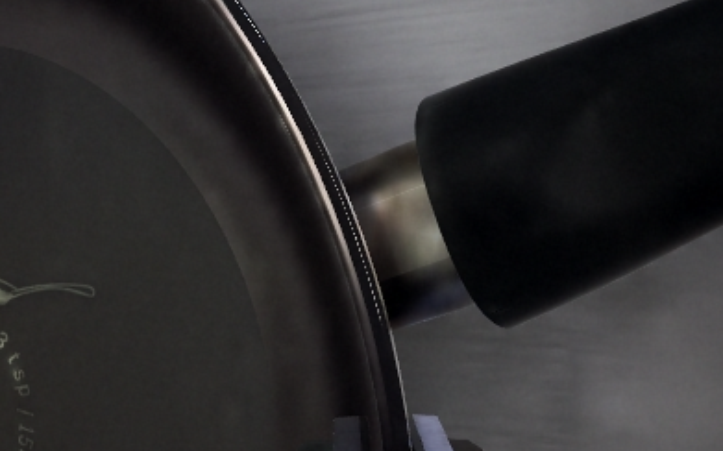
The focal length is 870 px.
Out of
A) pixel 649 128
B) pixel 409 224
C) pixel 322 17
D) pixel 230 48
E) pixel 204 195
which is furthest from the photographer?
pixel 322 17

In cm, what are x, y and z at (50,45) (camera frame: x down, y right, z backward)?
(-4.7, -8.2, -22.9)

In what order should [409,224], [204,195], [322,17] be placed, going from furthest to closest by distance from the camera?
[322,17] > [204,195] > [409,224]

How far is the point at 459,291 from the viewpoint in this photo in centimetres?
14.8

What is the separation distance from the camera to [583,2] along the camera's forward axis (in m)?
0.209

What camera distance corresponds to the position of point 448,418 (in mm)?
231

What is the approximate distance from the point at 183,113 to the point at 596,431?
129 millimetres

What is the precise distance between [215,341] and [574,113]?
0.121 metres

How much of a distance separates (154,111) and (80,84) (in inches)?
0.94

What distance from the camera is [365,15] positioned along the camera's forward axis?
230 mm

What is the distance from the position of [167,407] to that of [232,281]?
0.038 meters

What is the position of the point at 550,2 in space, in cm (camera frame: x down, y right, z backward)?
(-5.3, 4.5, -21.2)

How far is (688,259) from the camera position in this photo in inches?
8.07

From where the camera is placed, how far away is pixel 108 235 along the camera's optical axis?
8.85 inches

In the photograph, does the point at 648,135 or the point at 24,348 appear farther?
the point at 24,348

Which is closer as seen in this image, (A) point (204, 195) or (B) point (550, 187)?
(B) point (550, 187)

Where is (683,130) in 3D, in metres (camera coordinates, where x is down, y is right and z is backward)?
(-0.012, 0.040, -0.111)

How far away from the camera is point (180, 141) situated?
0.216 metres

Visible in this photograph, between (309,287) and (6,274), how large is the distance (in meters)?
0.094

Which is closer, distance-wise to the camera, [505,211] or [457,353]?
[505,211]

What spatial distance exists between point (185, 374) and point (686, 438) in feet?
0.403

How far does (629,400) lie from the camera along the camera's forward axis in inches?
8.39

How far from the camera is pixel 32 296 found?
23.5 cm
